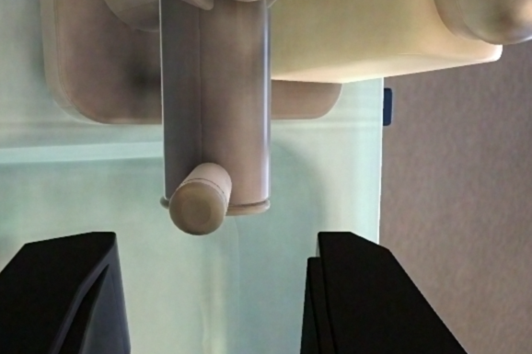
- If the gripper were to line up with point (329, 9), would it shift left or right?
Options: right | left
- right
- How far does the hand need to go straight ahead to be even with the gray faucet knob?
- 5 millimetres
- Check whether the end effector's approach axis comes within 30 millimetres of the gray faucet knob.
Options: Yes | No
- Yes
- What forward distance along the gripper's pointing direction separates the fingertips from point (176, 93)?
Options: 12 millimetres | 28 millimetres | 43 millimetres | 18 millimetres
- 43 millimetres
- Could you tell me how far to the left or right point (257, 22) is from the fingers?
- 8 millimetres to the right
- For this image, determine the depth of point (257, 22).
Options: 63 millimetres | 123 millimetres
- 123 millimetres
